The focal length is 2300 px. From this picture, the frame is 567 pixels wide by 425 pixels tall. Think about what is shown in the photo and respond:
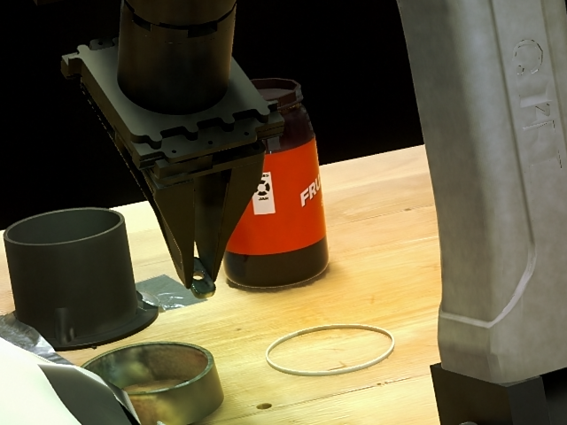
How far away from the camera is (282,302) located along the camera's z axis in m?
1.505

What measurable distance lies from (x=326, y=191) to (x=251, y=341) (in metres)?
0.305

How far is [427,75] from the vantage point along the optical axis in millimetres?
855

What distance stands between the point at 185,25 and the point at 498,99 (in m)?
0.317

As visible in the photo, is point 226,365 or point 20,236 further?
point 20,236

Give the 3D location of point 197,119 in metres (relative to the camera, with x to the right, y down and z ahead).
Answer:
(-0.043, -0.047, 1.153)

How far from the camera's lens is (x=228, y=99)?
1.166 meters

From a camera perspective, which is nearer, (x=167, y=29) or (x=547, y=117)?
(x=547, y=117)

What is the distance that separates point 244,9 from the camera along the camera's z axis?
6.616 feet

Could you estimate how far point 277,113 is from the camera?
117.1cm

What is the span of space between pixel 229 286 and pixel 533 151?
0.727 m

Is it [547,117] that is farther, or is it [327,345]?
[327,345]

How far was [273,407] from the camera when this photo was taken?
1335mm

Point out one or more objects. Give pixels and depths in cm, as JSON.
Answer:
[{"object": "rubber band", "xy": [342, 370], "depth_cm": 137.1}]

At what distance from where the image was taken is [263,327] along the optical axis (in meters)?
1.464

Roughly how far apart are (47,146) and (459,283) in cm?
119.9

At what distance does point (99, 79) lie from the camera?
1169mm

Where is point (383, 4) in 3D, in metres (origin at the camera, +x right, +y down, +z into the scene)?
(0.089, -0.185, 2.048)
